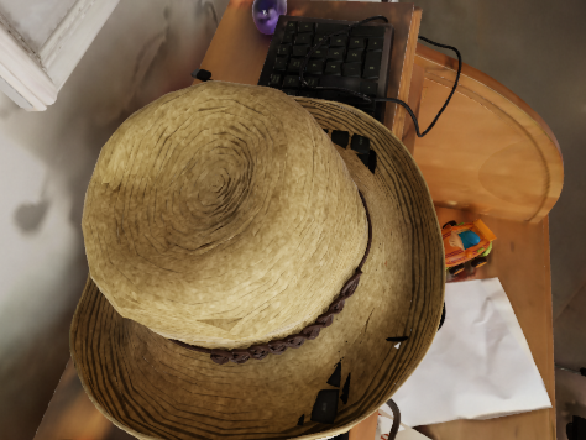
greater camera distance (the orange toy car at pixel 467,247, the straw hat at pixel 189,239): the orange toy car
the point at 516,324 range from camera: 65.3 cm
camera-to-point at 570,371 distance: 124.7 cm
